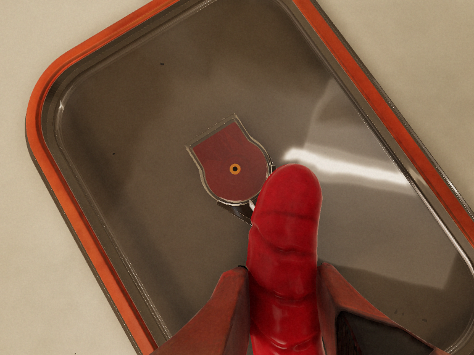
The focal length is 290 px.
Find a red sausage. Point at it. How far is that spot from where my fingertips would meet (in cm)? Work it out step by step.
Where the fingertips would meet: pixel (282, 285), depth: about 12.0 cm
Red sausage: pixel (278, 283), depth: about 10.5 cm
Forward = object depth - fingertip depth = 10.5 - 12.0 = -1.5 cm
Right of the fingertips: about -0.2 cm
Down from the fingertips: about -0.6 cm
Distance = sqrt(forward^2 + right^2 + down^2) = sqrt((-1.5)^2 + (-0.2)^2 + (-0.6)^2) = 1.6 cm
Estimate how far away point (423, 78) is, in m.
0.146
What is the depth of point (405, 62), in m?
0.147
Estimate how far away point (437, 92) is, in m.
0.145
